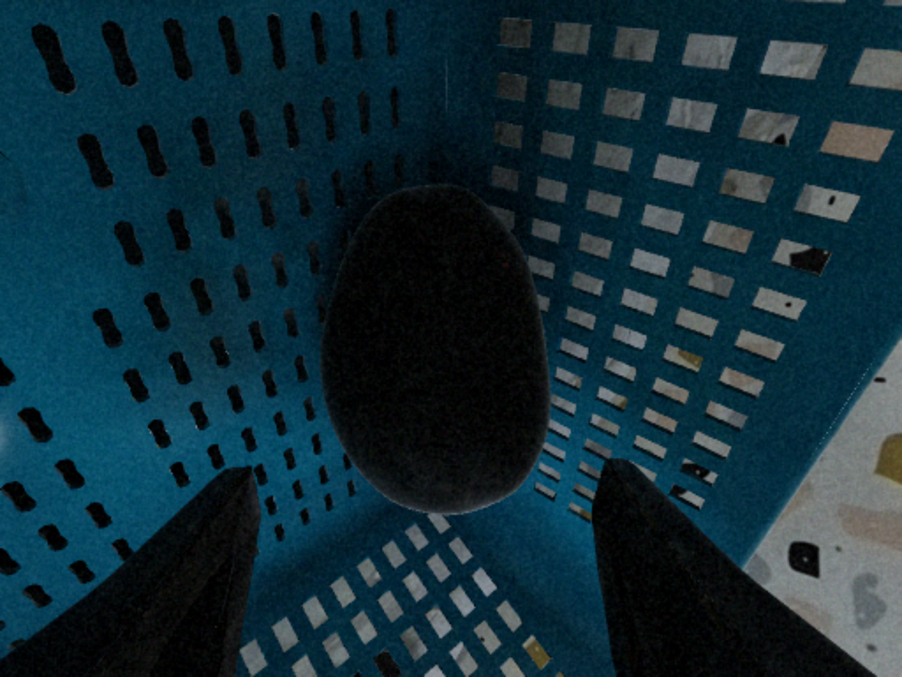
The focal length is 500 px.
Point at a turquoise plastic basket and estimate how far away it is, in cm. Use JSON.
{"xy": [548, 575], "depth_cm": 18.3}
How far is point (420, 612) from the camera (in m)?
0.17
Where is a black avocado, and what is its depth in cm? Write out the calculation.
Location: (418, 394)
Edges: (411, 187), (452, 514)
Span in the image = sqrt((452 - 411)^2 + (514 - 187)^2) = 330 px
True span: about 8.1 cm
Depth = focal length * true span / span in the image = 500 * 8.1 / 330 = 12.3 cm
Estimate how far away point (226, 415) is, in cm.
12.7
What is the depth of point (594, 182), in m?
0.11
